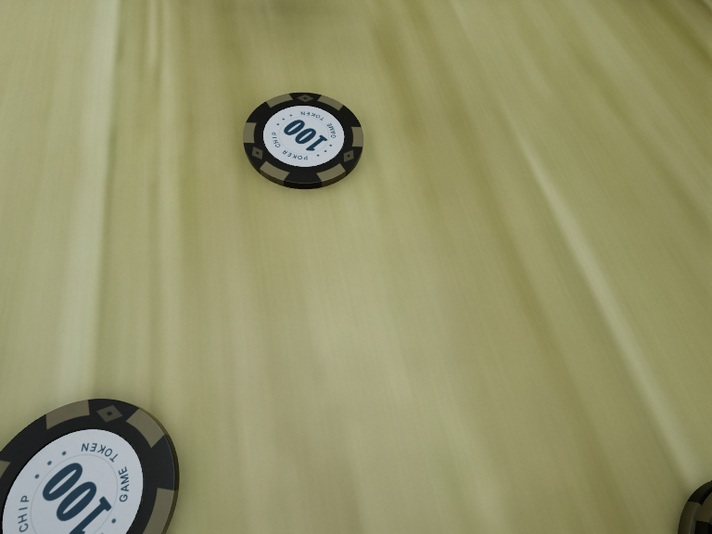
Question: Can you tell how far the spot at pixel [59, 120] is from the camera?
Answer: 12.8 centimeters

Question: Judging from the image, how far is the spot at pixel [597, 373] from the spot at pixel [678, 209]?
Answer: 7.3 centimeters

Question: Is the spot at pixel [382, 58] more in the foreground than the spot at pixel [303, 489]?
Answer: nope

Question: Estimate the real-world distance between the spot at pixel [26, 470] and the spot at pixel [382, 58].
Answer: 16.7 centimeters

